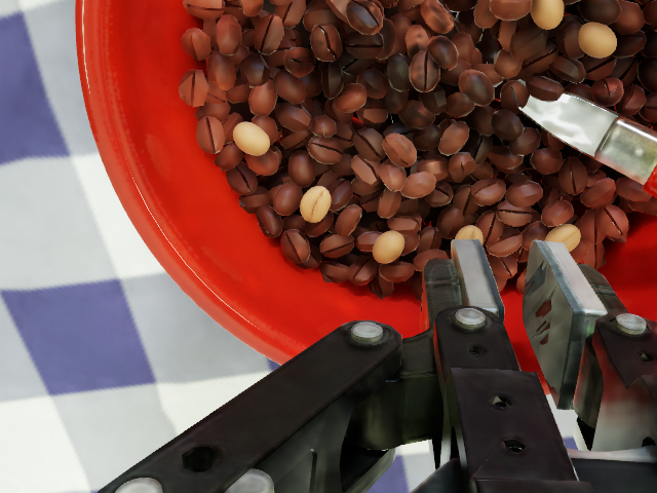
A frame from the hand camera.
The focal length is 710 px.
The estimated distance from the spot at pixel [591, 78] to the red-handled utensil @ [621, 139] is 2 centimetres.
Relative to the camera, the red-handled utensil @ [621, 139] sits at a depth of 16 centimetres.
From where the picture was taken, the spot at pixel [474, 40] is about 18 centimetres away.
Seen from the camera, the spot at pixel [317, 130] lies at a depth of 18 centimetres.
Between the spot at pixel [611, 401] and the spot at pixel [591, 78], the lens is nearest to the spot at pixel [611, 401].
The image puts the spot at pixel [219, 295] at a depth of 17 centimetres.
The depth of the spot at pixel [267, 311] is 18 centimetres.
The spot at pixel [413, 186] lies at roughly 18 centimetres from the camera.
